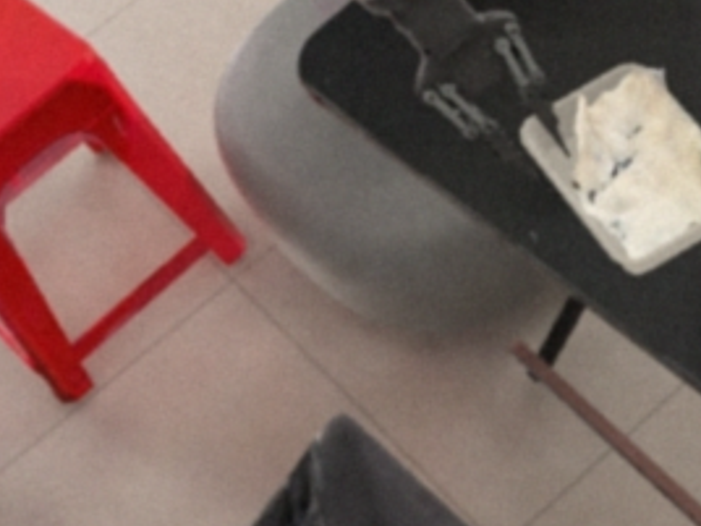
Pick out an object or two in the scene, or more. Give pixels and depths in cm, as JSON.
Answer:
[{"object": "translucent rectangular plastic container", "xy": [636, 176], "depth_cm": 120.7}, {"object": "red stool", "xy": [17, 105], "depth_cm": 187.6}]

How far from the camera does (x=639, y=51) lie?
1.29 meters

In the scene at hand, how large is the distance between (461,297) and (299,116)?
324 millimetres

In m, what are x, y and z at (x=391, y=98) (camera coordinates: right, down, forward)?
(0.036, -0.145, 1.339)

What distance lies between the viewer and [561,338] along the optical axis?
194.1 centimetres

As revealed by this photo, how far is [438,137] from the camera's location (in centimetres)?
130.1

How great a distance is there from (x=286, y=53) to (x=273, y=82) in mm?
50

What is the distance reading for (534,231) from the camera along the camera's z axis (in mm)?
1221

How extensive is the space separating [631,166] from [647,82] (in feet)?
0.23

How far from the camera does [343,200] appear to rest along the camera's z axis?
1.91 metres

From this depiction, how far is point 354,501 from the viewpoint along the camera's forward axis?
179.7 cm

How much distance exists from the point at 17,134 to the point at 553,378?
2.386 ft

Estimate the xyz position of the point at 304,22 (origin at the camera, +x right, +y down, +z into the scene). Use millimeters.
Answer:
(-62, -330, 2097)

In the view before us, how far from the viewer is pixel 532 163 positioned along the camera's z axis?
1.26 meters

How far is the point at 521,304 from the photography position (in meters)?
1.99
